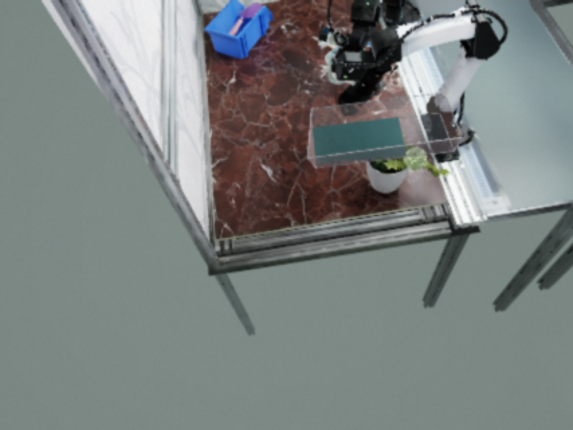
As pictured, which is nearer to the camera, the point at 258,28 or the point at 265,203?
the point at 265,203

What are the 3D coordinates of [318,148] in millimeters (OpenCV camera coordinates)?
(76, -157, 1091)

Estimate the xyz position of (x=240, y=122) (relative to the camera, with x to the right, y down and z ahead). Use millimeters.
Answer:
(-161, -324, 1628)

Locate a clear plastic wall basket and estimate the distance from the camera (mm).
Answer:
(418, 118), 1112 mm

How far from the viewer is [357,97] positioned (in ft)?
4.263

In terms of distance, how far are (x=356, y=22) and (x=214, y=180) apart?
2.162 ft

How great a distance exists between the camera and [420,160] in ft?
4.162

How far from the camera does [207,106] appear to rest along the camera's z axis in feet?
5.520

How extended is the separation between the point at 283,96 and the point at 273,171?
13.18 inches

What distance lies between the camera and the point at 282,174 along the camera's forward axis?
1497 millimetres

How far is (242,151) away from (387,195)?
19.83 inches

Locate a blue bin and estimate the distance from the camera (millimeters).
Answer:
(248, 38), 1775 millimeters

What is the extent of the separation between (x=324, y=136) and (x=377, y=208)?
380mm

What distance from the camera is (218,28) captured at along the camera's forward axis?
1794 mm

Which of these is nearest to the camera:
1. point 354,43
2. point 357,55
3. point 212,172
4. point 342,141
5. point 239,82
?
point 342,141

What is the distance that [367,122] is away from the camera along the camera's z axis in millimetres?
1116

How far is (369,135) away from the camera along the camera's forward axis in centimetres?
109.7

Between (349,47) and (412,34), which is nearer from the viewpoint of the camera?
(412,34)

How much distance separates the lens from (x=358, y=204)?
1.409 meters
